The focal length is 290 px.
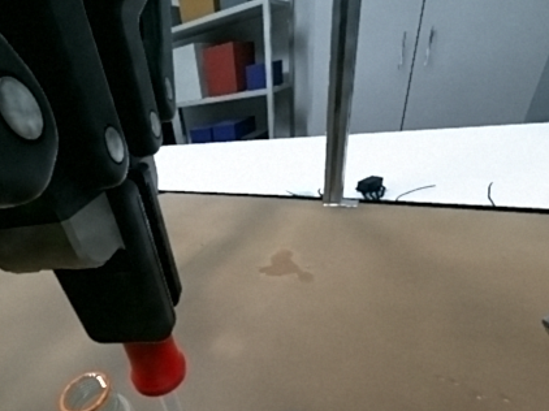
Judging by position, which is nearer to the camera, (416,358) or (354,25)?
(416,358)

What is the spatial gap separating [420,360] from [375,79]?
5.330ft

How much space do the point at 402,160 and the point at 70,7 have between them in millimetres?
1116

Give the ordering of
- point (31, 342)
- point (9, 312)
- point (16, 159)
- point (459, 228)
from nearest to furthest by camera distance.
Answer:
point (16, 159) < point (31, 342) < point (9, 312) < point (459, 228)

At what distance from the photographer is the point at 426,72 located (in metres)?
1.706

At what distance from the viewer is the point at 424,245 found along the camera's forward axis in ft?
1.932

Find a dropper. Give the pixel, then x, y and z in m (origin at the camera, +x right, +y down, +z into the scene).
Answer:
(154, 372), at (-0.033, 0.046, 0.065)

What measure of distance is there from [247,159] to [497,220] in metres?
0.872

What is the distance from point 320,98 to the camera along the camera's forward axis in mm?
1870

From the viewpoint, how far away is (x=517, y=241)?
59.1cm

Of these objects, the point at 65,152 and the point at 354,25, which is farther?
the point at 354,25

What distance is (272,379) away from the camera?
0.312 meters

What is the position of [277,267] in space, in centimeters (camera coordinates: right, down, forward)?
(-0.7, 12.5, 53.3)

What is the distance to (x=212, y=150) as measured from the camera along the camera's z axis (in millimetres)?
1575

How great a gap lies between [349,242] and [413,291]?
6.42 inches

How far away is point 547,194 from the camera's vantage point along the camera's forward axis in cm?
76.9

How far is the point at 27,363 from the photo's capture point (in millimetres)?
307

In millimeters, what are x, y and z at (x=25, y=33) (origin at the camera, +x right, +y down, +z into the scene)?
(-28, -18, 31)
